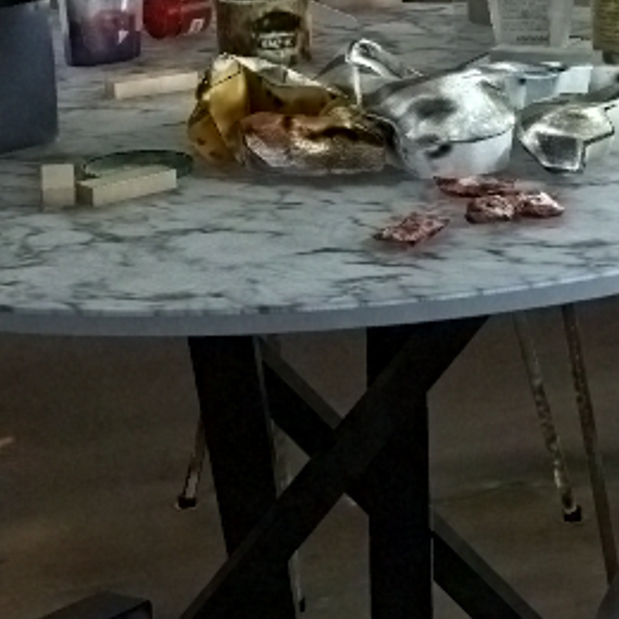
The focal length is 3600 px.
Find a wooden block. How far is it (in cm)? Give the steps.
Pixel: (144, 184)
Endpoints: (76, 196), (175, 173)
Span in pixels = √((175 - 76)² + (196 - 173)²) = 102 px
Actual span ≈ 7.9 cm
Distance from the camera = focal length · actual span / span in pixels = 3600 · 7.9 / 102 = 278.8 cm
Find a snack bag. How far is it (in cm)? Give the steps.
Pixel: (253, 132)
Endpoints: (197, 102), (385, 143)
Span in pixels = √((385 - 197)² + (143 - 102)²) = 192 px
Actual span ≈ 14.6 cm
Distance from the camera = focal length · actual span / span in pixels = 3600 · 14.6 / 192 = 273.8 cm
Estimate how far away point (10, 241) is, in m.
2.602
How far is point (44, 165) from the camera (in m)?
2.763
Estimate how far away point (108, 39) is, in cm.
318.5
